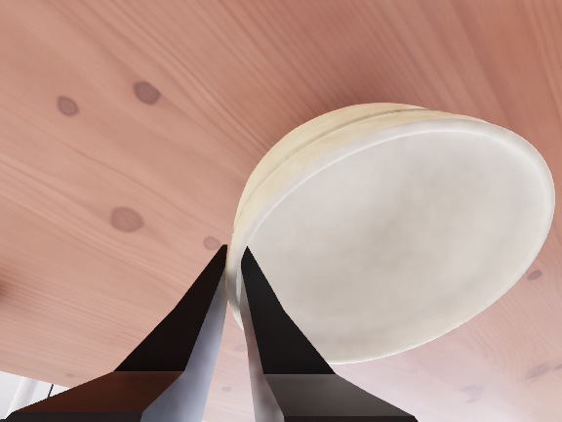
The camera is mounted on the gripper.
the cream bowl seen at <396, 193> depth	0.17 metres
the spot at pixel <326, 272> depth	0.18 metres
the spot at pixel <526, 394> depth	0.47 metres
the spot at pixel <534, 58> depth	0.17 metres
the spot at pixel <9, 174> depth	0.15 metres
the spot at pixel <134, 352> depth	0.07 metres
